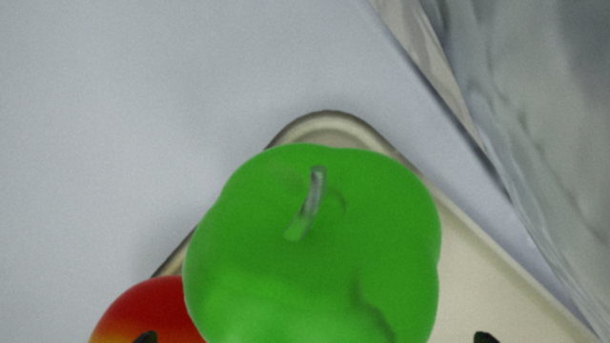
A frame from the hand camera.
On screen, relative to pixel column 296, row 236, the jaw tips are lower.
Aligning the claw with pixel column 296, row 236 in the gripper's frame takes 1 centimeter to the left and 2 centimeters up.
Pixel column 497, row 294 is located 12 centimeters from the end effector's fingertips.
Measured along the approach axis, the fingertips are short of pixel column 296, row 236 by 1 centimeter.
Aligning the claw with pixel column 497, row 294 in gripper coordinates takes 10 centimeters to the right and 4 centimeters down.
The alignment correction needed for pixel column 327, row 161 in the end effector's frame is 0 centimeters to the right and 4 centimeters up.
